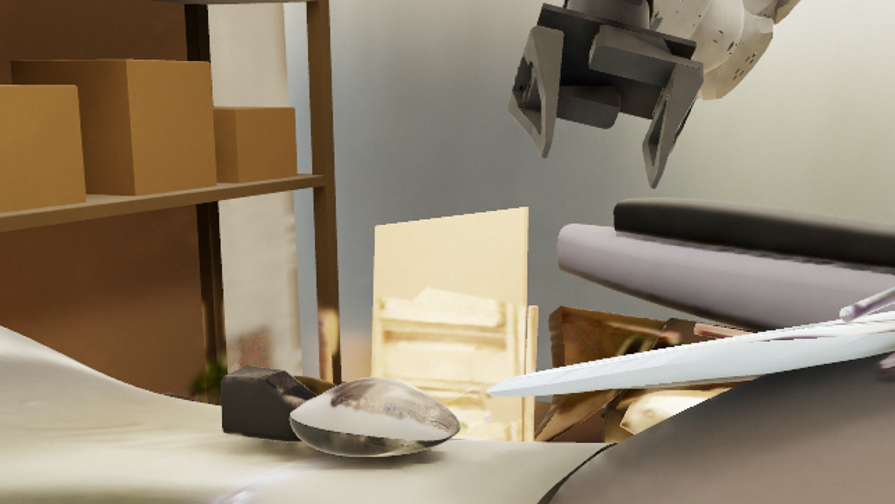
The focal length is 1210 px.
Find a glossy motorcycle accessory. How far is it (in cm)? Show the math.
Location: (382, 404)
Opposite edges: (336, 453), (342, 384)
Size in pixels = sqrt((342 - 336)^2 + (453 - 384)^2) = 69 px
Physical size: about 4.0 cm
Depth = focal length * physical size / size in pixels = 1210 * 4.0 / 69 = 70.1 cm
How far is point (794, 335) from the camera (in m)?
0.51
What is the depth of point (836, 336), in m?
0.50
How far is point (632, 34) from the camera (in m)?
0.77
